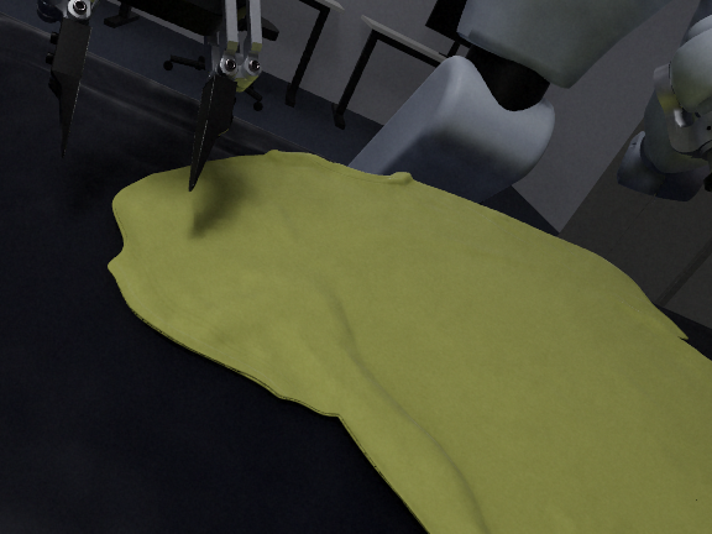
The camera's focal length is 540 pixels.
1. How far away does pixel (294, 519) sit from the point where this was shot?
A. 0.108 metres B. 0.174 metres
B. 0.174 metres
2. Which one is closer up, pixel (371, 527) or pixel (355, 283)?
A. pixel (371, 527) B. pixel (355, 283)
A. pixel (371, 527)
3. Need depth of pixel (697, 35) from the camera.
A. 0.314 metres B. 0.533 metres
B. 0.533 metres
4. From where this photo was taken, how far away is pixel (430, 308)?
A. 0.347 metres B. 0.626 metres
A. 0.347 metres
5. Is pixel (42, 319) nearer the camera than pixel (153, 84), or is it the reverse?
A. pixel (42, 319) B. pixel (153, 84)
A. pixel (42, 319)
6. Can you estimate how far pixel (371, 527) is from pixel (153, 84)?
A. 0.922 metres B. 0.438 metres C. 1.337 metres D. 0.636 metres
B. 0.438 metres
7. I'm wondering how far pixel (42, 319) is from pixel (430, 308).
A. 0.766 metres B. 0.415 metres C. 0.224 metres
C. 0.224 metres
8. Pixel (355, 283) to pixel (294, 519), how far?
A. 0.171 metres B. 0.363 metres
A. 0.171 metres
